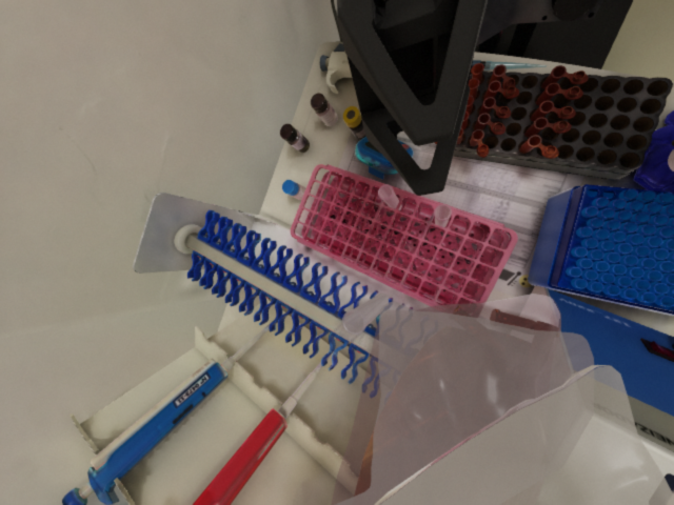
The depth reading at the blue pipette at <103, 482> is 20 centimetres.
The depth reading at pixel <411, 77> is 17 centimetres.
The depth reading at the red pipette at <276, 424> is 24 centimetres.
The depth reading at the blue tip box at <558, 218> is 26 centimetres.
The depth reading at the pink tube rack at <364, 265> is 34 centimetres.
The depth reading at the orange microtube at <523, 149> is 28 centimetres.
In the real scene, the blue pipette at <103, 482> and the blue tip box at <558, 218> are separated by 47 centimetres, point to point.
